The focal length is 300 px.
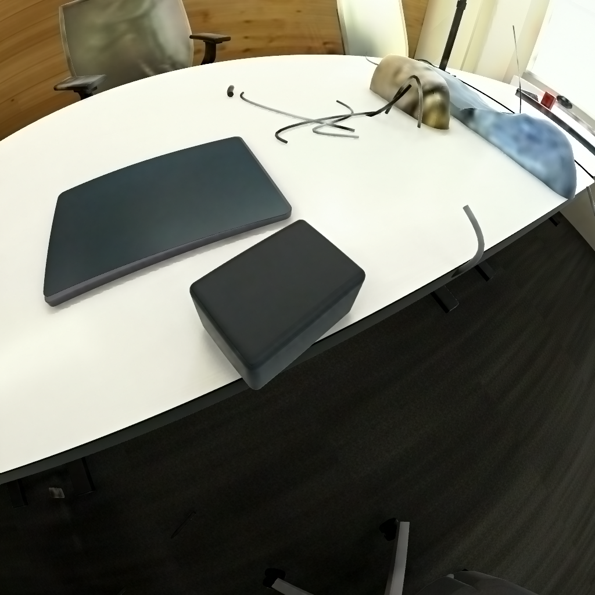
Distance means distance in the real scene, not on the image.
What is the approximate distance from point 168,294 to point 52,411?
0.130 metres

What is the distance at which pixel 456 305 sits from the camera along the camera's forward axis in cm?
113.3

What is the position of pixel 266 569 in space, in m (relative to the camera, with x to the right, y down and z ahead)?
(-0.089, 0.780, 0.608)

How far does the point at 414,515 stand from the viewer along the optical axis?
713 mm

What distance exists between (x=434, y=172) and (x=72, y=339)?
0.435m

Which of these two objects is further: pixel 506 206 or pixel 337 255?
pixel 506 206

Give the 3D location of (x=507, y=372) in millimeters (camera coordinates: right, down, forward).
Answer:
(862, 309, 995)

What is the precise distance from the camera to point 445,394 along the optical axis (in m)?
0.940

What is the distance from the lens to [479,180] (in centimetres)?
35.2

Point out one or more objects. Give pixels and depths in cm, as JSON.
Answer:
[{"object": "dark rectangular slab", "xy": [183, 196], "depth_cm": 26.3}, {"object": "black box", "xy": [271, 312], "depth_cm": 15.5}]

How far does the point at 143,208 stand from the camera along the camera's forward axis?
252mm

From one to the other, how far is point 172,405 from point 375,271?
0.603 ft

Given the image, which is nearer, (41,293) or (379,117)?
(41,293)

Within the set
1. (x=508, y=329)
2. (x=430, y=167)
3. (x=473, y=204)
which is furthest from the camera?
(x=508, y=329)

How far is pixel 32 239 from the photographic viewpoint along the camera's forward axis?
0.236 metres

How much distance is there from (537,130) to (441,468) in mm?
972

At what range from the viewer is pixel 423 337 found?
1.060m

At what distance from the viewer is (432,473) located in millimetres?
788
